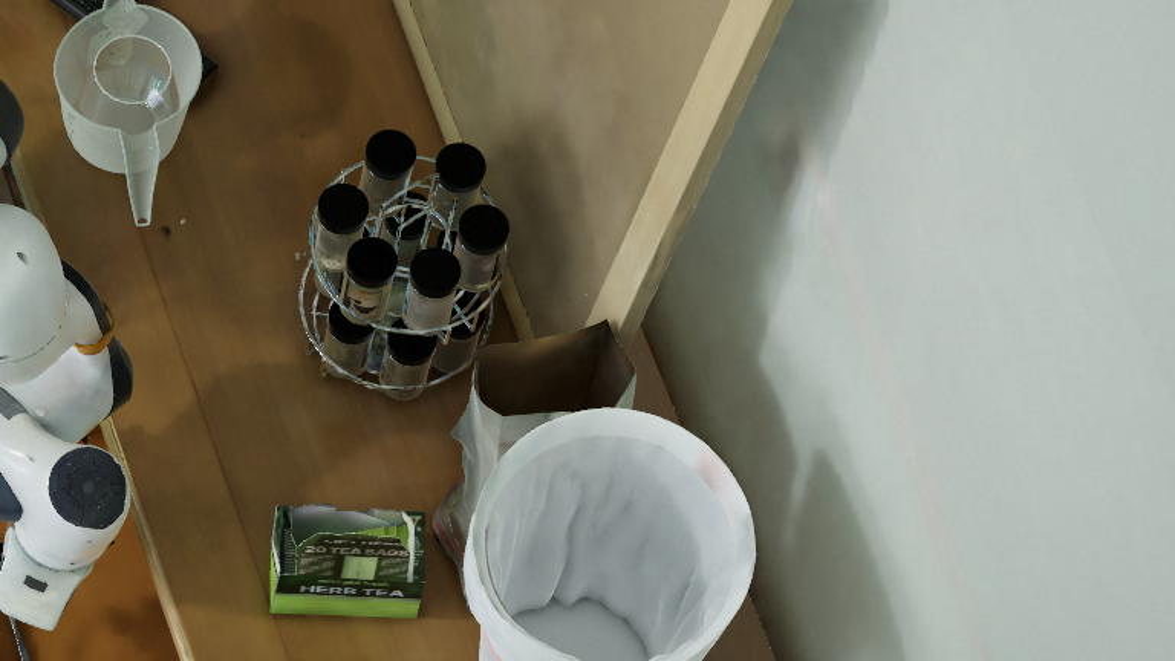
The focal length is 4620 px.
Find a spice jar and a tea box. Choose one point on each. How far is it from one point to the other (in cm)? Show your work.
Spice jar: pixel (476, 227), depth ~ 403.9 cm
Tea box: pixel (300, 573), depth ~ 403.6 cm
Gap across the image ~ 33.9 cm
Depth gap = 403.9 - 403.6 = 0.3 cm
Straight-line distance = sqrt(gap across the image**2 + depth gap**2) = sqrt(33.9**2 + 0.3**2) = 33.9 cm
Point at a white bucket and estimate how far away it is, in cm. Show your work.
Pixel: (603, 493)
Edge pixels: (468, 534), (754, 534)
Span in pixels = 754 - 468 = 286 px
True span ~ 24.3 cm
Depth = focal length * true span / span in pixels = 4620 * 24.3 / 286 = 392.5 cm
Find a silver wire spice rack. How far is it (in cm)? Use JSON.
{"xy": [380, 343], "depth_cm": 422.7}
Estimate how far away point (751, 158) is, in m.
3.950
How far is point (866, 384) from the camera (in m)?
3.814
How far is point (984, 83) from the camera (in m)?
3.378
